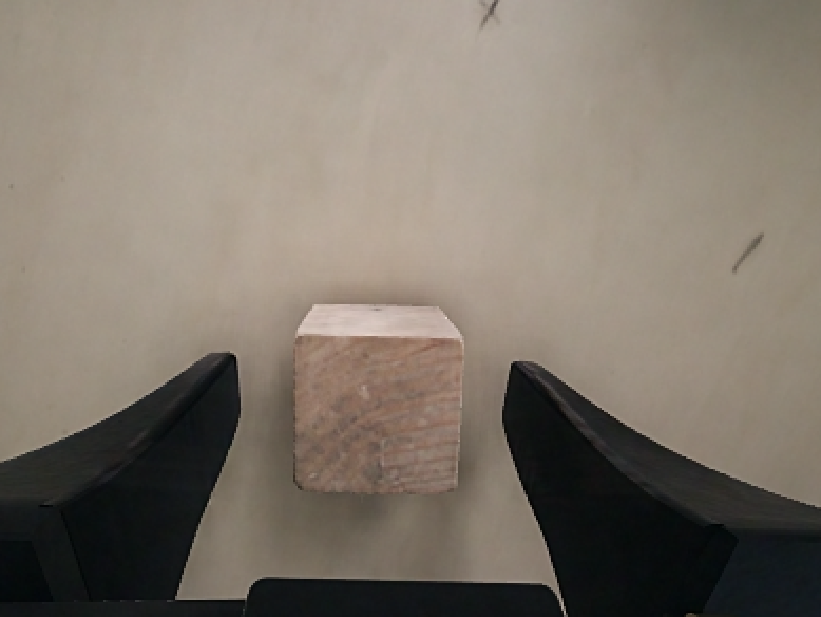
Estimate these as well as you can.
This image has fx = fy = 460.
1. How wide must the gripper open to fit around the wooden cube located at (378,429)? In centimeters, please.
A grasp on the wooden cube located at (378,429) requires a jaw opening of about 3.8 centimetres.
